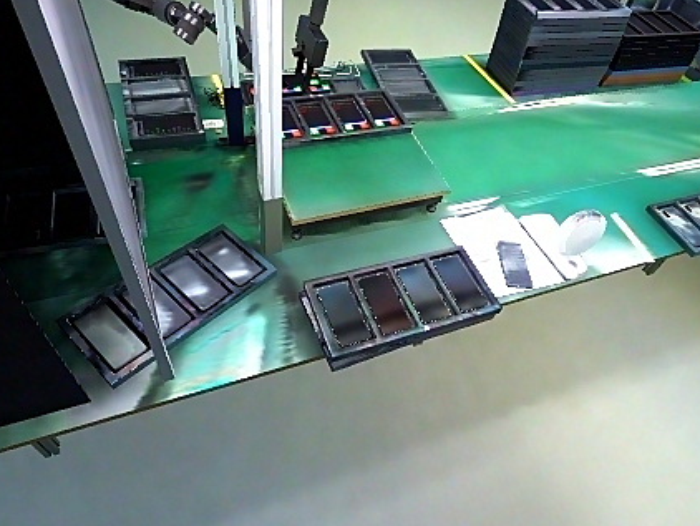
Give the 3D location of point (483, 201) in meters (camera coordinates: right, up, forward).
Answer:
(0.400, 0.184, 1.469)

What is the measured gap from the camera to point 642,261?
4.520ft

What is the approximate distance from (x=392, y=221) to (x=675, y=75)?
5.243ft

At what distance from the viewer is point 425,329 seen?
1.084 meters

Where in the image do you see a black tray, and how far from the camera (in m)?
[93,238], 1.209 m

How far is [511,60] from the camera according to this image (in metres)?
1.811

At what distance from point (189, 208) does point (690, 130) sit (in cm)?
185.9

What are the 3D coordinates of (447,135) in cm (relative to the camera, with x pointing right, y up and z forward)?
(32.8, 43.2, 166.4)

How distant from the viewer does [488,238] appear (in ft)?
4.480

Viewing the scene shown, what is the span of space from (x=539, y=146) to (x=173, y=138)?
1181 millimetres

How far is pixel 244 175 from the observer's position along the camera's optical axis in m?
1.433

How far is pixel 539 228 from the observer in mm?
1397

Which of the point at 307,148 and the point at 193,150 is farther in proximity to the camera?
the point at 193,150

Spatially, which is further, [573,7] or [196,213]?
[573,7]

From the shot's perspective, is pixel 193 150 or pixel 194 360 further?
pixel 193 150

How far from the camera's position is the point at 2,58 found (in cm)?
114.5

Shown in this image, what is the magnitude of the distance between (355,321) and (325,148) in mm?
548

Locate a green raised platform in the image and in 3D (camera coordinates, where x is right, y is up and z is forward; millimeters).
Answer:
(345, 185), at (-10, 205, 1309)

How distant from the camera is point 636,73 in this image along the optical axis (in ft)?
6.438
